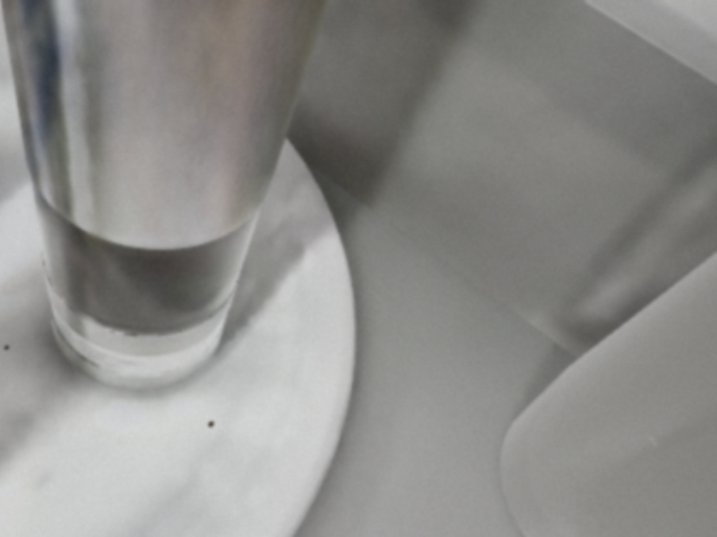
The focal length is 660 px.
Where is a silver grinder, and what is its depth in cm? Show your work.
Position in the image: (155, 338)
Edge pixels: (45, 280), (230, 302)
Apparent size = √((230 − 45)² + (302 − 280)²) = 186 px
Real size ≈ 4.4 cm
Depth = focal length × real size / apparent size = 660 × 4.4 / 186 = 15.6 cm
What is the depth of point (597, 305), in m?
0.204
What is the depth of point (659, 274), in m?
0.184
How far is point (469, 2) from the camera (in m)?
0.167
